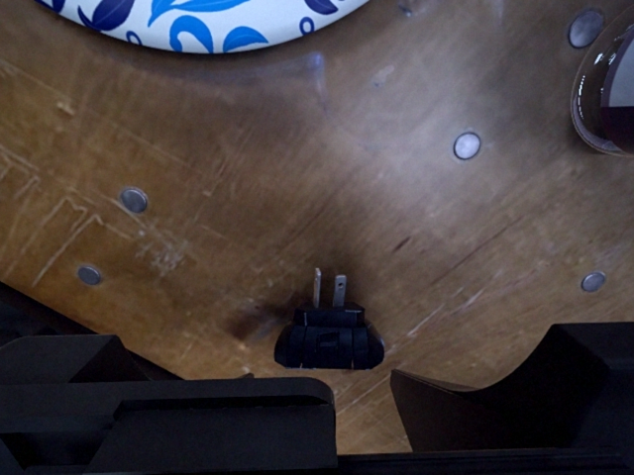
With a tolerance of 0.01 meters, is the gripper pointed at the black power adapter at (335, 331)?
A. No
B. Yes
Answer: A.
depth from camera for the black power adapter
A. 0.33 meters
B. 0.16 meters
Answer: B.
What left/right and up/down correction puts the surface at (315, 166) dead ahead of the jaws?
A. 0.00 meters to the left, 0.11 meters down
B. 0.00 meters to the left, 0.11 meters up
Answer: B.
Operator question: how far should I jog the arm left/right and up/down to center on the surface at (513, 30)?
A. 0.08 meters to the left, 0.17 meters down
B. 0.08 meters to the right, 0.17 meters up
C. 0.08 meters to the left, 0.17 meters up
D. 0.08 meters to the right, 0.17 meters down
Answer: B.
